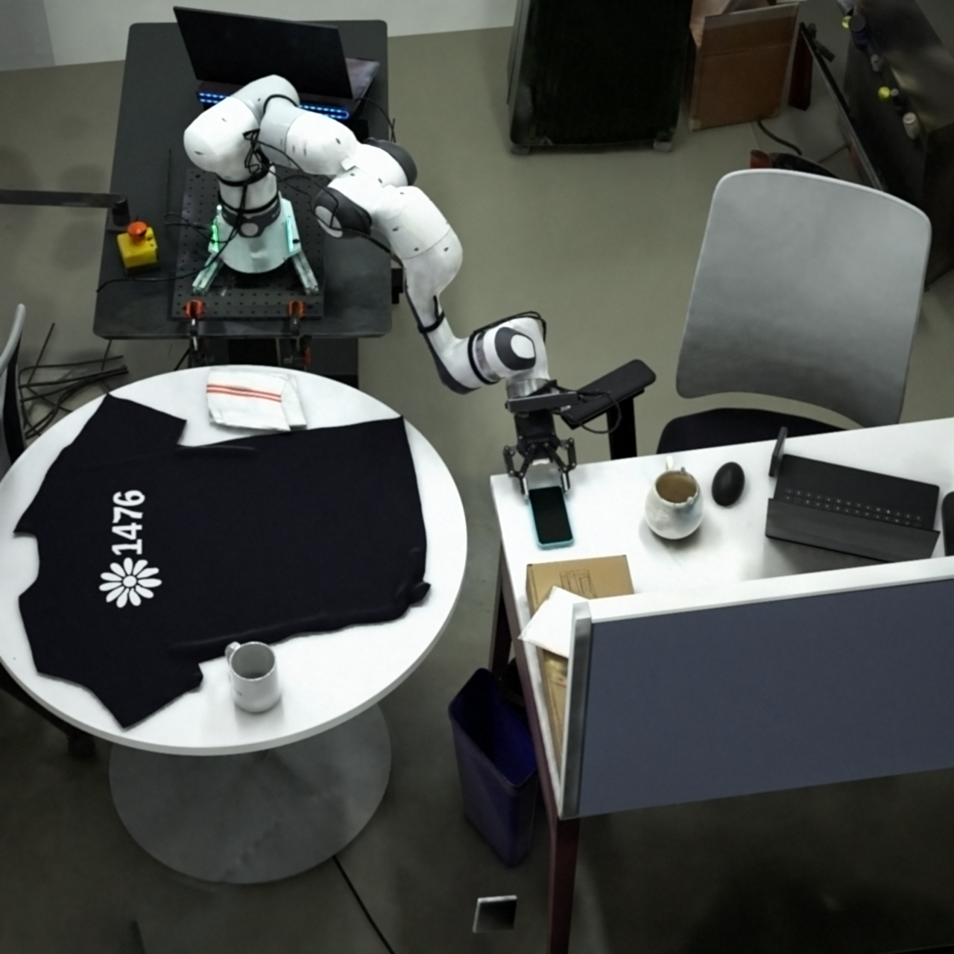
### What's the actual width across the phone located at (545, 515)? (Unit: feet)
0.2

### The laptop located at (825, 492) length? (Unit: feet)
1.0

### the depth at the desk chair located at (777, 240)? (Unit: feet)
13.3

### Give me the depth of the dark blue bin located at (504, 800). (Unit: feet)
13.1

